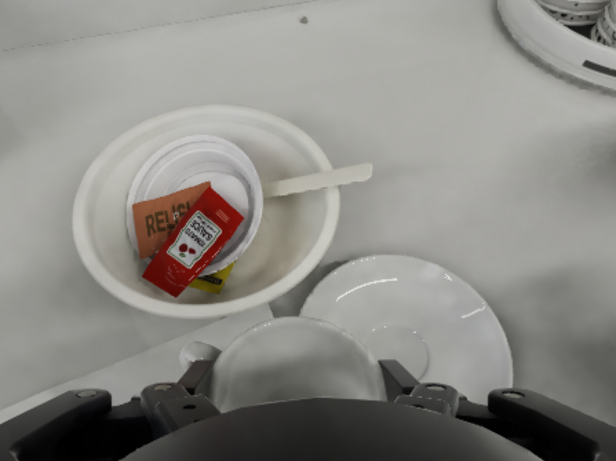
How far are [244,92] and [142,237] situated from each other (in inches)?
6.89

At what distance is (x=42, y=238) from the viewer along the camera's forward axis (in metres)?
0.292

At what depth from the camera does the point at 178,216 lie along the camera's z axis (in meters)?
0.275

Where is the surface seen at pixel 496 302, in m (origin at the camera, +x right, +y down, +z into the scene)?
(0.121, 0.047, 0.286)

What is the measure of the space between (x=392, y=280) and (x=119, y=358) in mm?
173

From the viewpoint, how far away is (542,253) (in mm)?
308

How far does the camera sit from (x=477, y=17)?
459 millimetres

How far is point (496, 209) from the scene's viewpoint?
327 mm

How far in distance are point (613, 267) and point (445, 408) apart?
27.3 cm

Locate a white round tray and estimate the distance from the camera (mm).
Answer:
(576, 50), 396 mm

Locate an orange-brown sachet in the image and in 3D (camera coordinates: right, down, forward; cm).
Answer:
(156, 212), at (-9.7, -1.1, 27.3)

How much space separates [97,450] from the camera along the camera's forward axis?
0.106m

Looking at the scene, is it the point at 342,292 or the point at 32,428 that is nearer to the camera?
the point at 32,428

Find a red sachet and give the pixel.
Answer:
(212, 220)

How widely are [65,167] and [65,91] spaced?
88mm

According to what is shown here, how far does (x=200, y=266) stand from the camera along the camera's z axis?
252 millimetres

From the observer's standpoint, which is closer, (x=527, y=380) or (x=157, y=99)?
(x=527, y=380)

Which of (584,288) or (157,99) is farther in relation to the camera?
(157,99)

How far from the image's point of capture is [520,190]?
338 millimetres

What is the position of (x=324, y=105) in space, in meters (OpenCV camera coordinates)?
(0.013, -0.106, 0.378)
